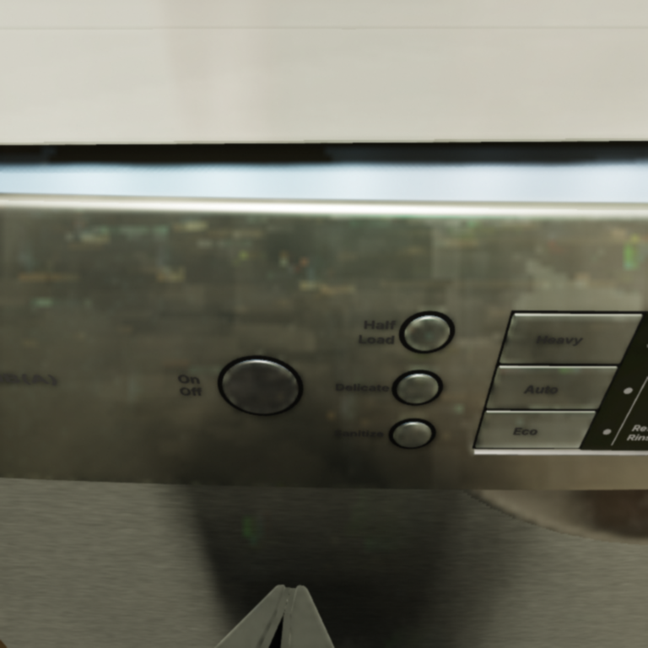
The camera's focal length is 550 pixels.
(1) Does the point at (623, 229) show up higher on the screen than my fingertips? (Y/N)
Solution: Y.
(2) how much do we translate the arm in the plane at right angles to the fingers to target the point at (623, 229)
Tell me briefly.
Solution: 6.8 cm right and 6.0 cm up, then it's aligned.
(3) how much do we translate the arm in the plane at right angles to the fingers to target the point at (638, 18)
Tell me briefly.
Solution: 6.3 cm right and 9.8 cm up, then it's aligned.
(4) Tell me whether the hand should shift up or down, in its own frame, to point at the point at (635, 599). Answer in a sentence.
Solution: For pointing at the point at (635, 599), the required vertical shift in the tool frame is down.
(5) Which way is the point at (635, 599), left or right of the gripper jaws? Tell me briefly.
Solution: From what I can see, right.
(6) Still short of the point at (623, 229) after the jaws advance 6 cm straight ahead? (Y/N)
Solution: N
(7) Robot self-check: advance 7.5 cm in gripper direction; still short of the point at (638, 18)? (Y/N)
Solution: N
